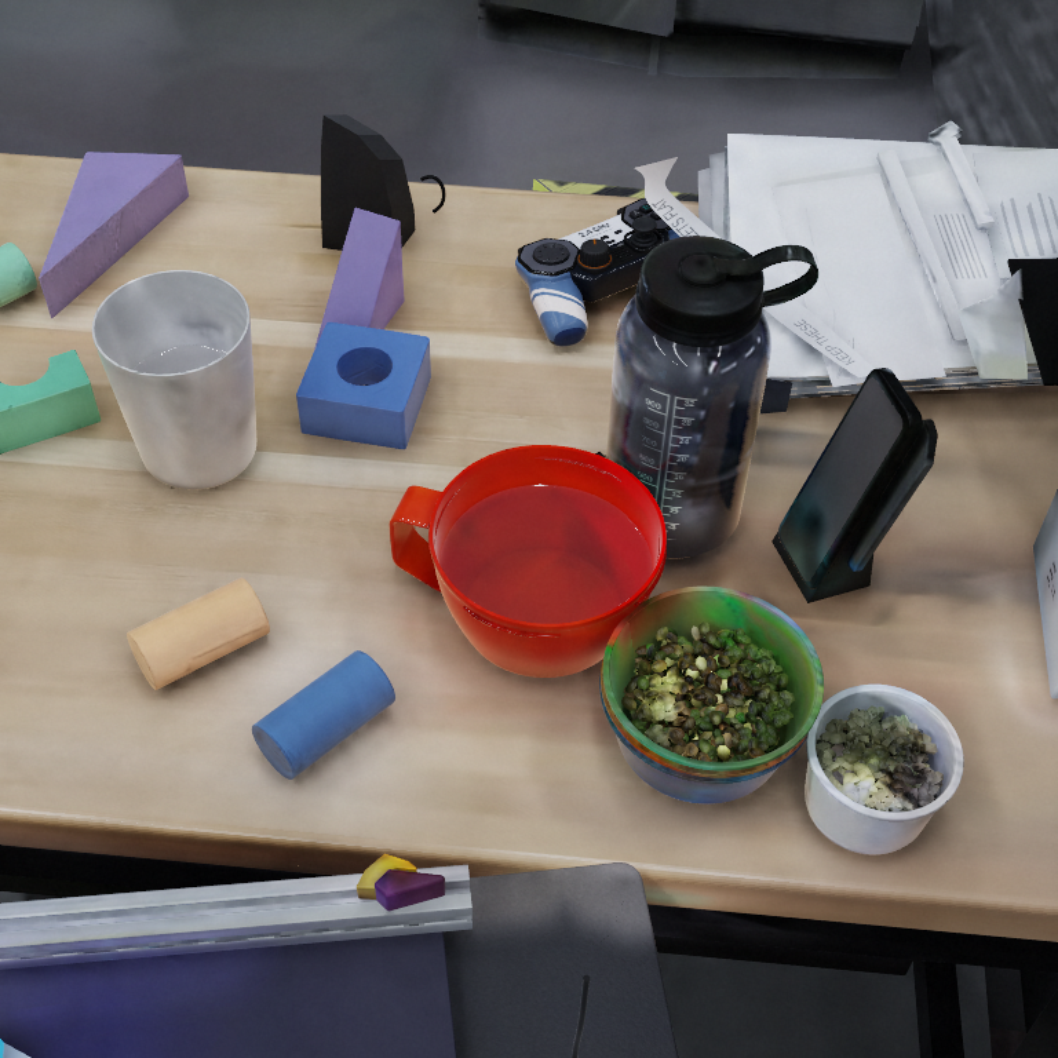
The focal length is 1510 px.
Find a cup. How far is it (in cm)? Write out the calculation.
Pixel: (201, 357)
Opposite edges: (168, 271), (181, 488)
Size in pixels = √((181 − 168)² + (488 − 271)²) = 217 px
Actual size ≈ 14.1 cm
Depth = focal length × actual size / size in pixels = 1510 × 14.1 / 217 = 98.1 cm
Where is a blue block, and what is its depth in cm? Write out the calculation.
Pixel: (345, 350)
Opposite edges: (304, 375), (425, 394)
Size in pixels = √((425 − 304)² + (394 − 375)²) = 122 px
Actual size ≈ 8.7 cm
Depth = focal length × actual size / size in pixels = 1510 × 8.7 / 122 = 107.7 cm
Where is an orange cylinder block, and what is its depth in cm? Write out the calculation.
Pixel: (178, 630)
Opposite edges: (137, 662), (260, 601)
Size in pixels = √((260 − 137)² + (662 − 601)²) = 137 px
Actual size ≈ 7.9 cm
Depth = focal length × actual size / size in pixels = 1510 × 7.9 / 137 = 87.1 cm
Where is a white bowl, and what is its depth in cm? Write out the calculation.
Pixel: (875, 832)
Opposite edges: (840, 845), (915, 694)
Size in pixels = √((915 − 840)² + (845 − 694)²) = 169 px
Actual size ≈ 9.4 cm
Depth = focal length × actual size / size in pixels = 1510 × 9.4 / 169 = 84.0 cm
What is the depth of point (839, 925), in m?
0.893
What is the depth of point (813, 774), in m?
0.820
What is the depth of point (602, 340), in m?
1.106
